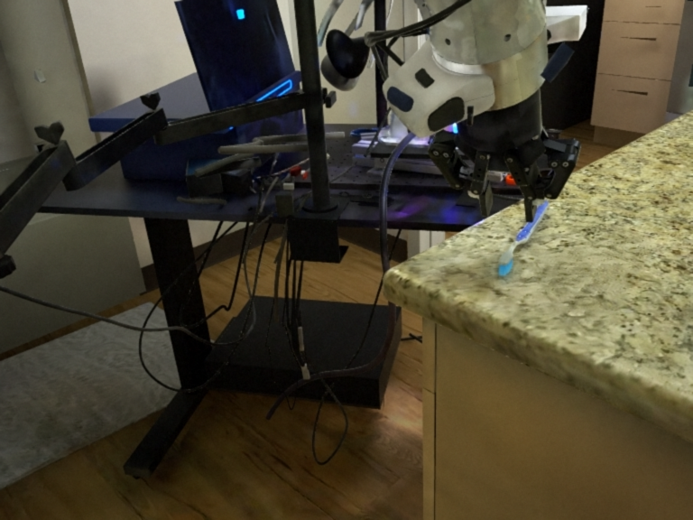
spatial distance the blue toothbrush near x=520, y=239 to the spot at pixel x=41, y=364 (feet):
5.9
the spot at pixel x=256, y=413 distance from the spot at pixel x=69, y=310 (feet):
3.8
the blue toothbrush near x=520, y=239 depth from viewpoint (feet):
2.2
